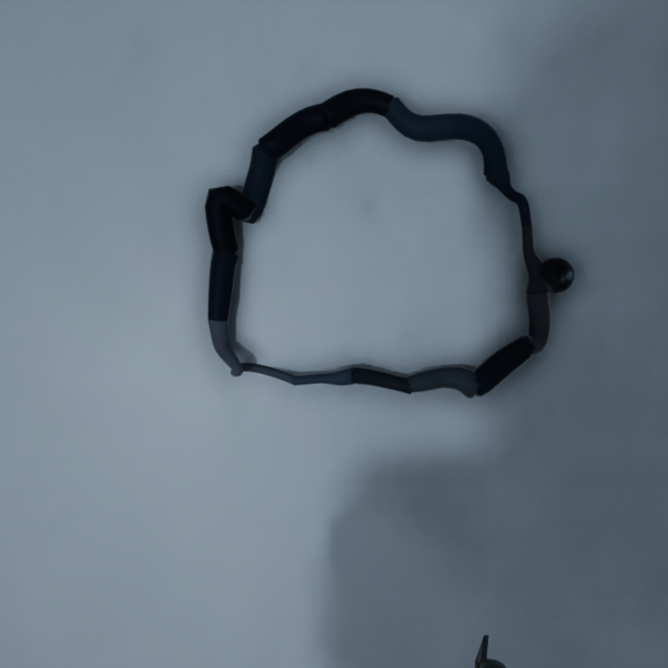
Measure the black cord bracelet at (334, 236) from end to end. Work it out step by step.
Real span ~ 7.3 cm
Opposite edges: (207, 226), (535, 253)
Apparent span = sqrt((535 - 207)**2 + (253 - 226)**2) = 329 px
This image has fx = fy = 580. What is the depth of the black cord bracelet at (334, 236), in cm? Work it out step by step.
Depth = focal length * real span / apparent span = 580 * 7.3 / 329 = 12.9 cm
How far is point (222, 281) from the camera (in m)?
0.129
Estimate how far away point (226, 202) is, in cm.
12.7
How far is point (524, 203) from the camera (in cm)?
12.8
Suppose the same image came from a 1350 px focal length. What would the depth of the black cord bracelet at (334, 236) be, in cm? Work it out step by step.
Depth = focal length * real span / apparent span = 1350 * 7.3 / 329 = 30.0 cm
